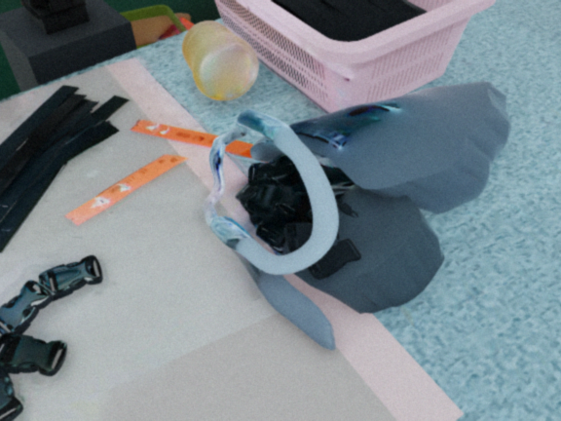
[INFO] farther one between the point at [39, 28] and the plastic buckle near [27, 310]: The point at [39, 28].
[INFO] point-to-point distance the long orange strip near [154, 128]–the point at [3, 115]: 17 cm.
[INFO] the long orange strip near [154, 128] depth: 60 cm.
[INFO] estimated 3D distance, the long webbing strap near [83, 130] to the plastic buckle near [27, 310]: 23 cm.
[INFO] nearer item, the point at [407, 211] vs the long webbing strap near [83, 130]: The point at [407, 211].
[INFO] d(the point at [322, 63], the point at [407, 211]): 19 cm.
[INFO] greater camera distance (the point at [322, 63], the point at [123, 65]): The point at [123, 65].
[INFO] larger camera distance the point at [3, 115] or the point at [180, 358]: The point at [3, 115].
